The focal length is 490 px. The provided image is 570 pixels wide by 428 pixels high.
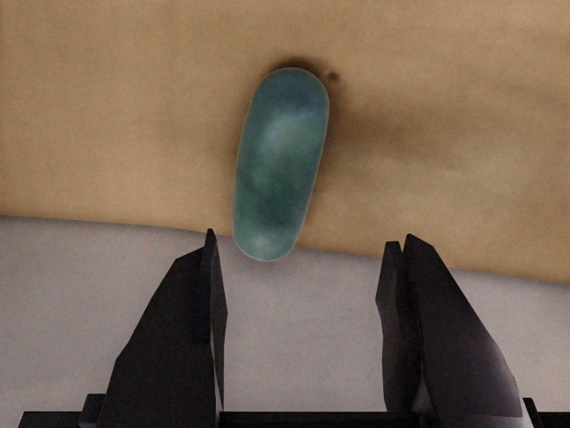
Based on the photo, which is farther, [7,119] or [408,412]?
[7,119]

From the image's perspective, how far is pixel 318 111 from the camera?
13.1cm

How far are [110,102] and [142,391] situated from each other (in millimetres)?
98

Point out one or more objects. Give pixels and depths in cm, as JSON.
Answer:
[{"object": "teal capsule", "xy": [274, 186], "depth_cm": 13.9}]

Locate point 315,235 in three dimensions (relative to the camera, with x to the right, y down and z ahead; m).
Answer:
(0.012, 0.008, 0.188)

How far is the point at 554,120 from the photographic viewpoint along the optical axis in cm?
15.3

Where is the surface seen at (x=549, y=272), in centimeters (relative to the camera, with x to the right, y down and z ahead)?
(10.8, 2.4, 20.2)

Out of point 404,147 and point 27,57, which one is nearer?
point 27,57

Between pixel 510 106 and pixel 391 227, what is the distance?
0.194 ft

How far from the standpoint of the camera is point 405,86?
0.146 meters

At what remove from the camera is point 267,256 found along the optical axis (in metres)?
0.163

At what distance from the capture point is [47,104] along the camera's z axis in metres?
0.148

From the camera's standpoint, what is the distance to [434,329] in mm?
89

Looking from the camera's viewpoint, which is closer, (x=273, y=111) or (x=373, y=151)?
(x=273, y=111)

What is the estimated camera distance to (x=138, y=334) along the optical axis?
3.53 inches

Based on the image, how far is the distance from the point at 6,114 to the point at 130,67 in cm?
4.2

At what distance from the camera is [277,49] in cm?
13.9

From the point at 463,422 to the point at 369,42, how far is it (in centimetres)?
10.1
